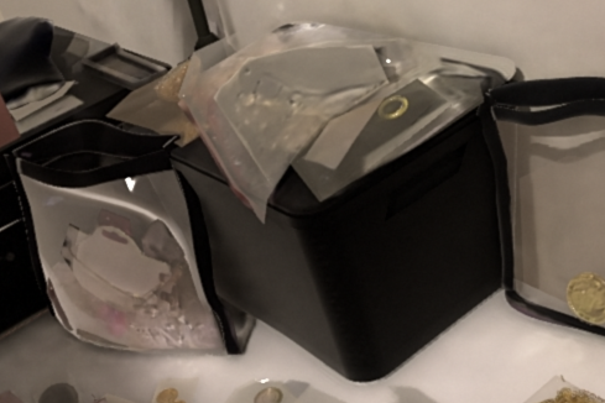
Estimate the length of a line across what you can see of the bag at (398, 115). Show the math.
True size ~ 12.3 cm
Edge pixels: (298, 173), (465, 77)
Apparent size = sqrt((465 - 298)**2 + (173 - 77)**2) = 193 px
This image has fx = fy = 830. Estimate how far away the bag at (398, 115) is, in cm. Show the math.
Distance from the camera = focal length * true size / apparent size = 830 * 12.3 / 193 = 52.9 cm
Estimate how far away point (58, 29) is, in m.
1.01
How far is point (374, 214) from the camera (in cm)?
51.8
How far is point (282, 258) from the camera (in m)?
0.56
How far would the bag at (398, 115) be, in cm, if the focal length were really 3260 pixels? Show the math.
Distance from the camera = focal length * true size / apparent size = 3260 * 12.3 / 193 = 207.8 cm
